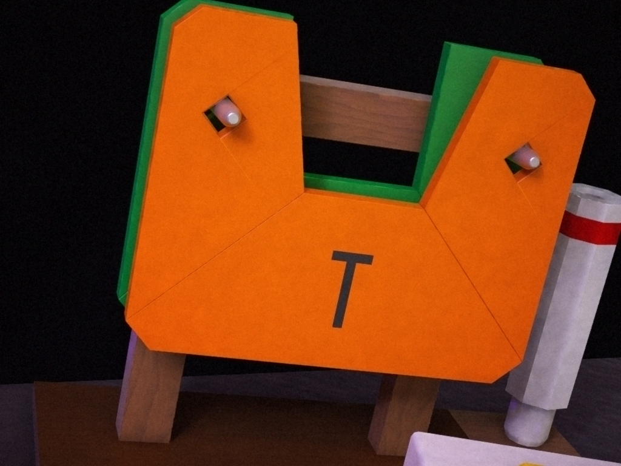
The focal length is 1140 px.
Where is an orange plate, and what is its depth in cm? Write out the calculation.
Position in the image: (282, 276)
Edge pixels: (148, 172), (554, 244)
Size in the image = sqrt((554 - 148)^2 + (244 - 172)^2) = 412 px
True size: about 15.0 cm
Depth = focal length * true size / size in the image = 1140 * 15.0 / 412 = 41.5 cm
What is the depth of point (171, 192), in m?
0.379
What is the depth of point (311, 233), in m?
0.395
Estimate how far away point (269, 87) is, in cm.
37.4
